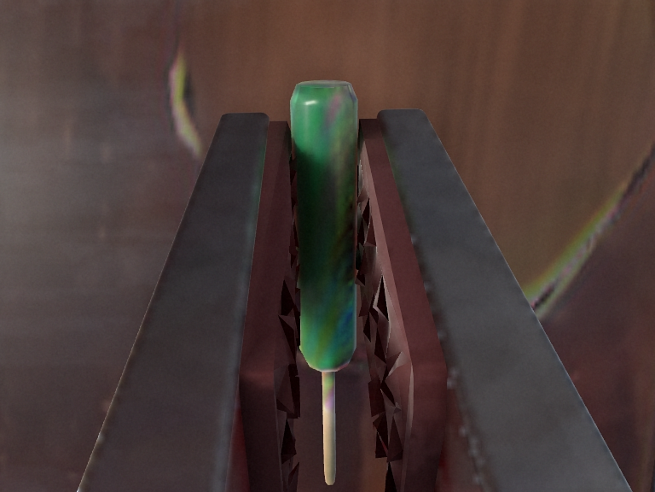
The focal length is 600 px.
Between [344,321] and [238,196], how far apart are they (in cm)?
2.4

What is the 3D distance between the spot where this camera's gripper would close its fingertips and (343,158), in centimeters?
1.1

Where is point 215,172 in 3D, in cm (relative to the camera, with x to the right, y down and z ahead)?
(-1.0, -0.7, 5.4)

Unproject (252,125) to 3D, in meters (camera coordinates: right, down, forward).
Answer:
(-0.008, -0.013, 0.063)

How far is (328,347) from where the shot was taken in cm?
7.0

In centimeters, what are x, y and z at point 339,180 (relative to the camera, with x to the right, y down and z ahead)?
(0.1, -0.7, 6.2)

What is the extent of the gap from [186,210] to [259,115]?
21 mm

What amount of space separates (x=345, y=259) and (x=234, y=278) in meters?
0.027

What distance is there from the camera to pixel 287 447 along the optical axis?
3.9cm

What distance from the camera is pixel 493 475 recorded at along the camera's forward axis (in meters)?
0.028

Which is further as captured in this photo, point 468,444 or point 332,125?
point 332,125

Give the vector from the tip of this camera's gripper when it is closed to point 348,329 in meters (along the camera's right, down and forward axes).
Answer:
(0.003, 0.017, -0.002)

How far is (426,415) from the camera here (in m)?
0.035

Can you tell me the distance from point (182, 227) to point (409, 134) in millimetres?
26

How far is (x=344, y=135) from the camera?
6.0 centimetres

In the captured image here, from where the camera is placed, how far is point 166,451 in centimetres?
2.9

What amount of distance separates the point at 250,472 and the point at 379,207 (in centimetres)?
2.3

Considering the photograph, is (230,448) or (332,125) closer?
(230,448)

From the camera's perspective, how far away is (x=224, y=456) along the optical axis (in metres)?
0.029

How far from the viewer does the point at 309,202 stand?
0.063 metres

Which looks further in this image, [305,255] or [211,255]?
[305,255]

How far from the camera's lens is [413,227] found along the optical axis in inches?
1.83

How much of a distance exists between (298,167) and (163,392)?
1.36 inches
